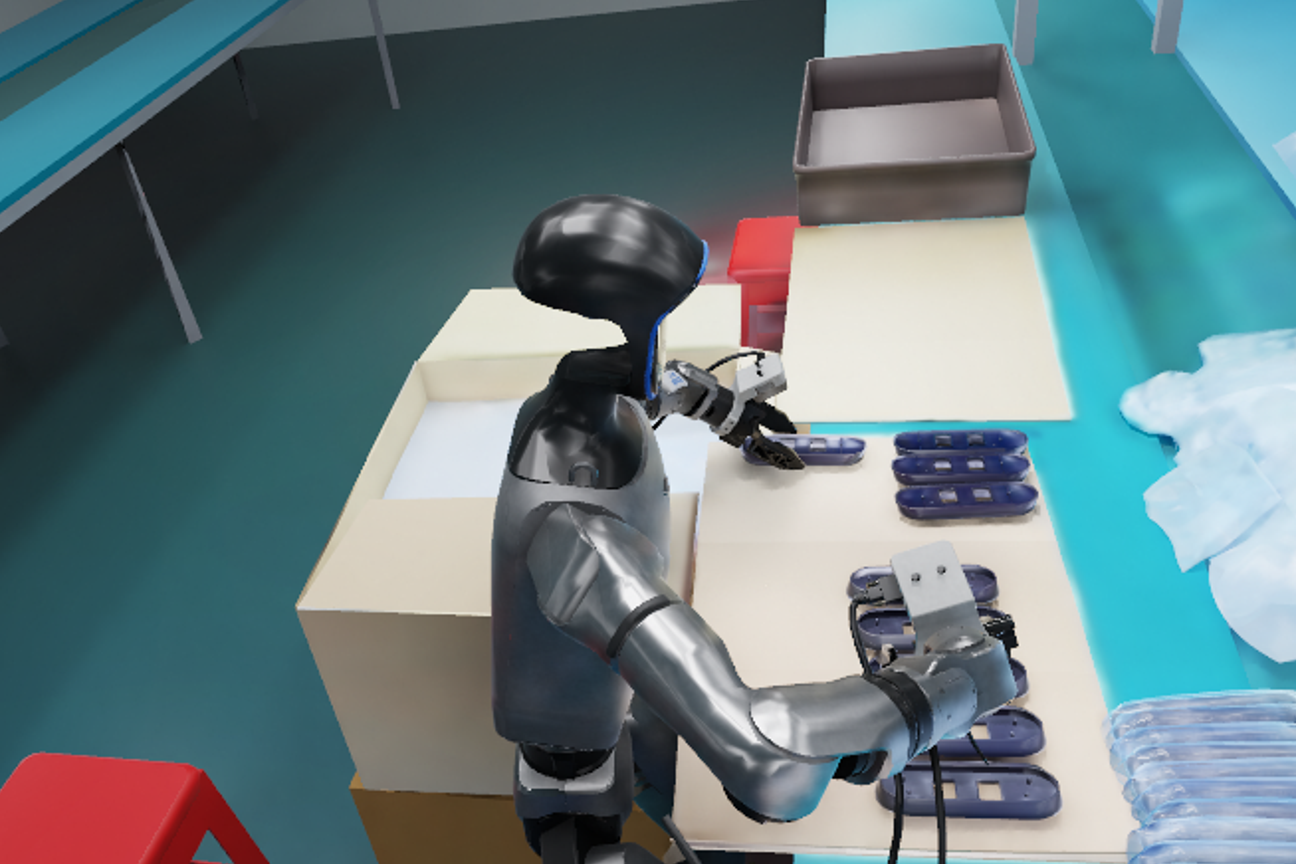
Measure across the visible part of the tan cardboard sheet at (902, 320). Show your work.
True span ≈ 36.5 cm
Opposite edges: (784, 321), (1045, 319)
Span in pixels = √((1045 − 784)² + (321 − 319)²) = 261 px
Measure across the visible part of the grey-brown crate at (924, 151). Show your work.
True span ≈ 40.1 cm
Opposite edges: (797, 140), (1030, 128)
Span in pixels = √((1030 − 797)² + (140 − 128)²) = 233 px
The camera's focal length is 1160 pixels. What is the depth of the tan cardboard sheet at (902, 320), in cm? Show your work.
Distance = focal length × true span ÷ span in pixels = 1160 × 36.5 ÷ 261 = 162.2 cm
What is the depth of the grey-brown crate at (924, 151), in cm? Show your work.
Distance = focal length × true span ÷ span in pixels = 1160 × 40.1 ÷ 233 = 199.6 cm
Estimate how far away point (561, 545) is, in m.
0.82
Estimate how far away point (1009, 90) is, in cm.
214.8
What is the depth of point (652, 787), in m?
1.28
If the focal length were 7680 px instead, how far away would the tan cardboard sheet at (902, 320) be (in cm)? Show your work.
Distance = focal length × true span ÷ span in pixels = 7680 × 36.5 ÷ 261 = 1074.0 cm
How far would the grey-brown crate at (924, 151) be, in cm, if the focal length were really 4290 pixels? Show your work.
Distance = focal length × true span ÷ span in pixels = 4290 × 40.1 ÷ 233 = 738.3 cm
